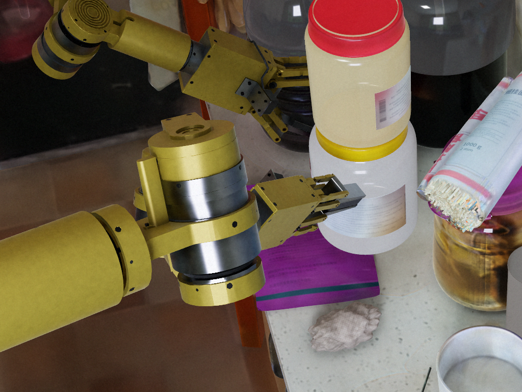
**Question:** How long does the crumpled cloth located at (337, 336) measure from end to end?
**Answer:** 0.3 feet

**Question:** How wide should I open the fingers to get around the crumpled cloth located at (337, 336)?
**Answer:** 0.2 feet

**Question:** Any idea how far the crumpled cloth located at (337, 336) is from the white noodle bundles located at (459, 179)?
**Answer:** 0.9 feet

